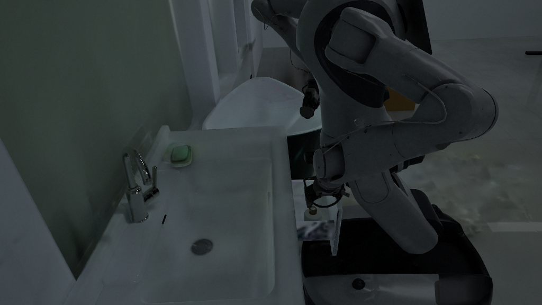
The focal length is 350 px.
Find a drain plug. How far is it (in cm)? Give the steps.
Pixel: (207, 245)
Edge pixels: (191, 247), (212, 247)
Size in pixels = 212 - 191 = 21 px
Real size ≈ 6.9 cm
Depth = focal length · real size / size in pixels = 350 · 6.9 / 21 = 115.0 cm
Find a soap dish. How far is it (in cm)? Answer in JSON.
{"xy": [179, 163], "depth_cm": 126.8}
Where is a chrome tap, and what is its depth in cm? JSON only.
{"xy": [134, 197], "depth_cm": 97.5}
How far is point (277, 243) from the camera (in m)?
0.933
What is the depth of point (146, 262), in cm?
90.7
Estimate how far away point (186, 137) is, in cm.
145.2
